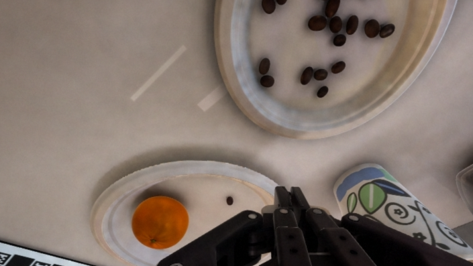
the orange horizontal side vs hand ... left
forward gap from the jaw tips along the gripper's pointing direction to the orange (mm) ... 25
